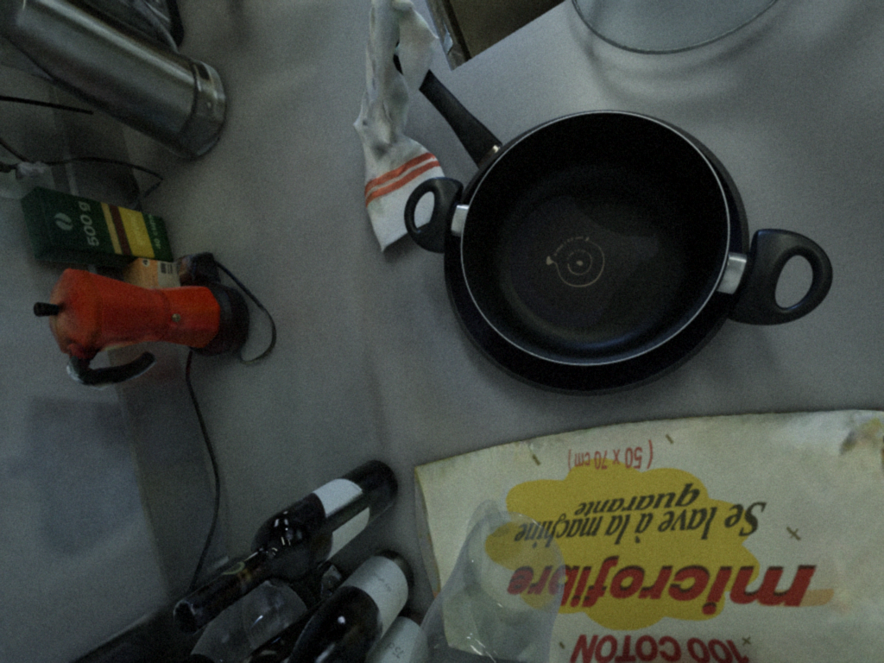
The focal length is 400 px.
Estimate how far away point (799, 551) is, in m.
0.41
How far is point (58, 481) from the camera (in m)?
0.55
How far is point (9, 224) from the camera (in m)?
0.60
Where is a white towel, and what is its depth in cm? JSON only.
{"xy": [387, 122], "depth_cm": 51.5}
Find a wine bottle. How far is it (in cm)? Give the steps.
Pixel: (342, 514)
Edge pixels: (183, 634), (387, 464)
Size in the image = sqrt((387 - 183)^2 + (634 - 464)^2) = 266 px
Actual size: about 28.7 cm
Distance = focal length * actual size / size in the image = 400 * 28.7 / 266 = 43.2 cm
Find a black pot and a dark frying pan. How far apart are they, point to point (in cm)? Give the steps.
Black pot: pixel (634, 190), depth: about 46.5 cm
Dark frying pan: pixel (574, 255), depth: about 49.1 cm
Difference in the image plane: about 9.4 cm
Depth difference = 49.1 - 46.5 = 2.6 cm
Total distance = sqrt(difference in the image plane^2 + depth difference^2) = sqrt(9.4^2 + 2.6^2) = 9.8 cm
